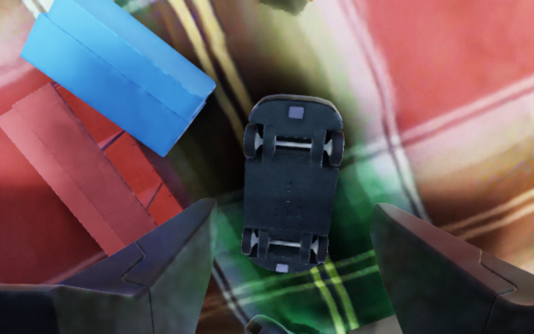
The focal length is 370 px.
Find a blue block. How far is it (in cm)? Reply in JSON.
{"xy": [116, 58], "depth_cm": 9.5}
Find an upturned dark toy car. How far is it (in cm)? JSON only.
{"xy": [304, 147], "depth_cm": 10.8}
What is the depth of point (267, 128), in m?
0.10
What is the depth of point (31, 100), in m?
0.10
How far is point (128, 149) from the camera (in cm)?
12.9
